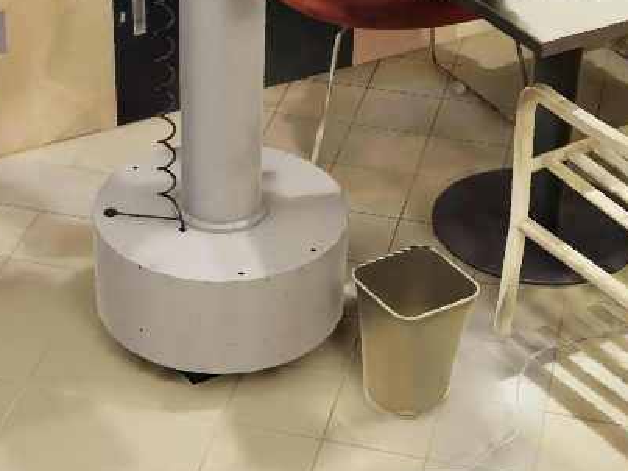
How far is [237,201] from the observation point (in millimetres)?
3114

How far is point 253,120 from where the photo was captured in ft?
9.969

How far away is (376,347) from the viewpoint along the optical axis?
3.060m

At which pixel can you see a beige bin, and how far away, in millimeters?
(427, 331), 2990 millimeters

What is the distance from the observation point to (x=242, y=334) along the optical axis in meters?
3.071

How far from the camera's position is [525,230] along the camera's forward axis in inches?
125.13

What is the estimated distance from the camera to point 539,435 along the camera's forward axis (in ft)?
10.171

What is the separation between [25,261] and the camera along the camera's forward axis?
11.546 feet

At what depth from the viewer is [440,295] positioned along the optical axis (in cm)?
314.8
